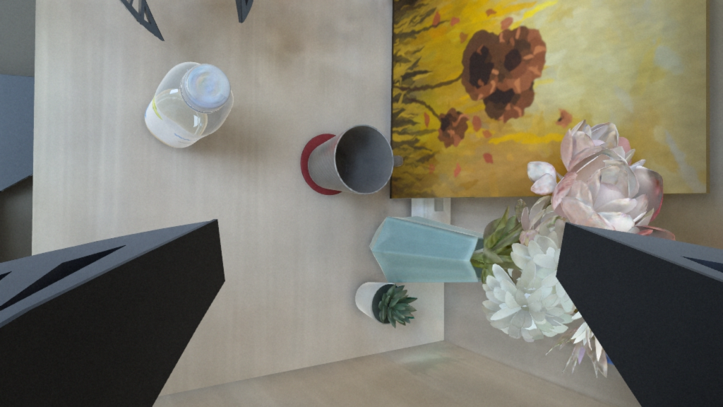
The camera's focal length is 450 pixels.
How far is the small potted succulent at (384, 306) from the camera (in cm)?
62.1
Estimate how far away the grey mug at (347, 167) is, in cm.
60.8
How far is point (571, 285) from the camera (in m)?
0.071
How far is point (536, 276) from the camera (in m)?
0.385
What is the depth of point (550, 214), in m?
0.439
